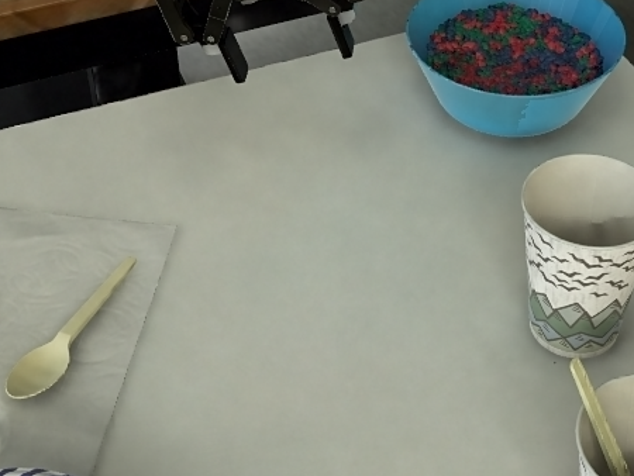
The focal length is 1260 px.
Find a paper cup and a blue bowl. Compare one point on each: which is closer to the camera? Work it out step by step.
Paper cup: at (596, 210), depth: about 83.5 cm
Blue bowl: at (557, 4), depth: about 107.3 cm
Comparison: 83.5 < 107.3
Closer to the camera: paper cup
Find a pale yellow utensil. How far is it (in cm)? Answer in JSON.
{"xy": [613, 462], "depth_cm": 66.3}
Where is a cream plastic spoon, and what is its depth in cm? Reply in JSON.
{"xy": [41, 365], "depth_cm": 82.0}
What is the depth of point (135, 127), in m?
1.021
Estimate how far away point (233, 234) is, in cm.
92.3
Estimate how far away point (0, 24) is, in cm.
119.0
